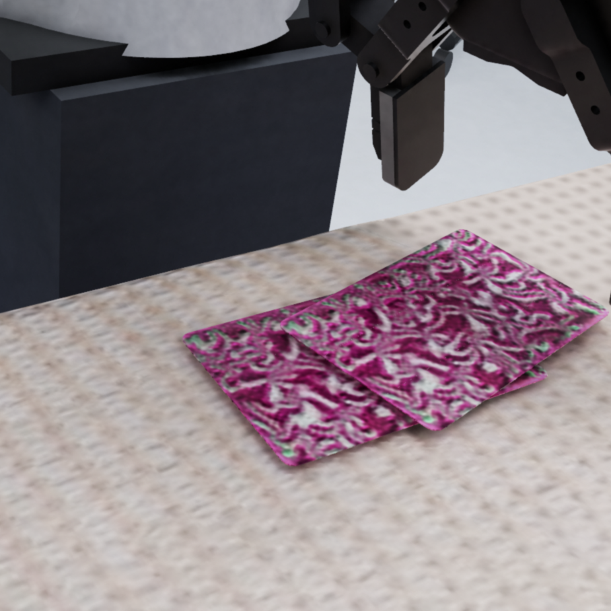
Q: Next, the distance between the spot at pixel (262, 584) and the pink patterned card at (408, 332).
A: Approx. 3.8 inches
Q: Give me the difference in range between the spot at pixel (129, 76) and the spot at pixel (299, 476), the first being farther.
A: Approx. 6.8 inches
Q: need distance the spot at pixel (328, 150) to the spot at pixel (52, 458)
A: Approx. 11.1 inches
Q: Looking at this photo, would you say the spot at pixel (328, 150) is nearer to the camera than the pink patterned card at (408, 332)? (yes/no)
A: No
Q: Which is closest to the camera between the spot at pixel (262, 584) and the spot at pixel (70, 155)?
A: The spot at pixel (262, 584)
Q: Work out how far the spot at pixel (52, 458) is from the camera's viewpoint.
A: Approx. 11.0 inches
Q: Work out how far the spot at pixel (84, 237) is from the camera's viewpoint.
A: Approx. 18.7 inches
